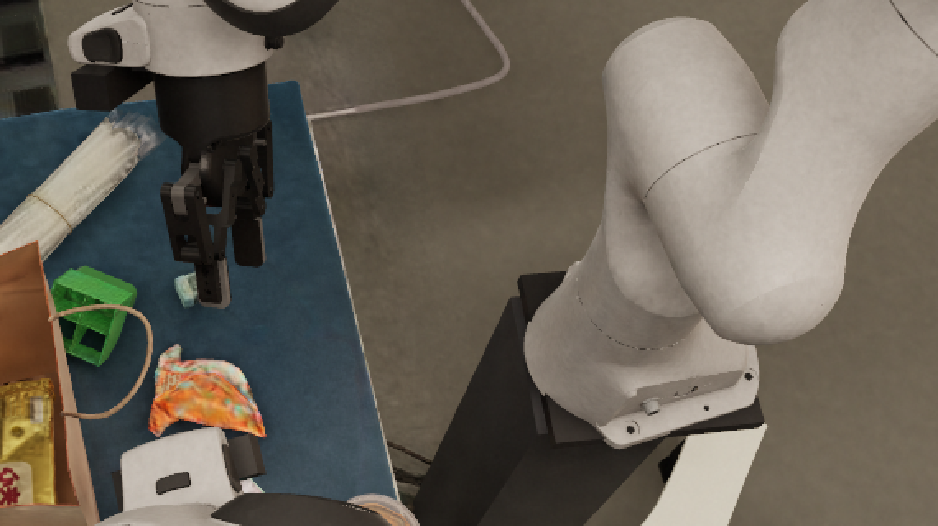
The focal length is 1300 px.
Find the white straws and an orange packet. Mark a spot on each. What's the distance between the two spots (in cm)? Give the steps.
White straws: pixel (112, 153), depth ~ 123.5 cm
Orange packet: pixel (213, 398), depth ~ 112.9 cm
Gap across the image ~ 24.5 cm
Depth gap = 123.5 - 112.9 = 10.6 cm
Distance = sqrt(gap across the image**2 + depth gap**2) = sqrt(24.5**2 + 10.6**2) = 26.7 cm
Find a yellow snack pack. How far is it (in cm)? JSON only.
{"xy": [20, 457], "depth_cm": 108.0}
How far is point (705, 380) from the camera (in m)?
1.17
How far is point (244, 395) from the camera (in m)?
1.15
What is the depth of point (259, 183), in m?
0.92
